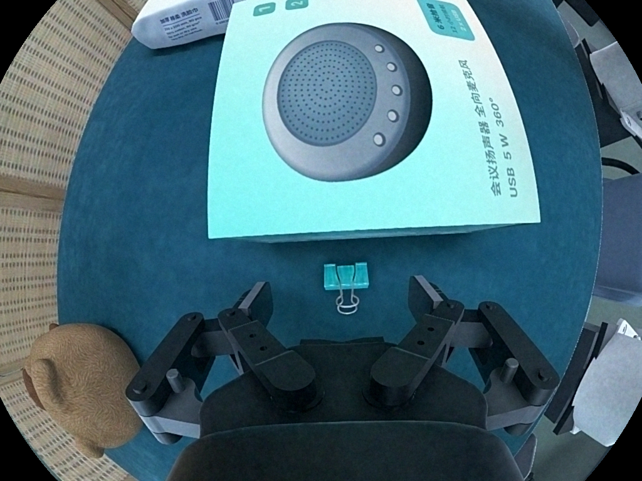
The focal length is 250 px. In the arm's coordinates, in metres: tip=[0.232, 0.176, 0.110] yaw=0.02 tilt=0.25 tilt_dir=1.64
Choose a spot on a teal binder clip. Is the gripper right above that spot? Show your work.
Teal binder clip: pixel (353, 274)
Where the gripper would land: (340, 286)
Error right in the image: about 0.010 m
Error up in the image: about 0.007 m
Image right, in the arm's axes = (cos(yaw), sin(yaw)) = (cos(0.02), sin(0.02)) = (1.000, 0.020)
Image up, in the arm's axes = (-sin(yaw), cos(yaw)) = (-0.020, 1.000)
Move = error right * image right + error up * image up = 0.010 * (1.000, 0.020) + 0.007 * (-0.020, 1.000) = (0.010, 0.007) m
Target = tip + move = (0.232, 0.176) + (0.010, 0.007) = (0.242, 0.183) m
Distance to move = sqrt(0.010^2 + 0.007^2) = 0.012 m
Lined up (within 0.02 m)? 0.012 < 0.02, so yes
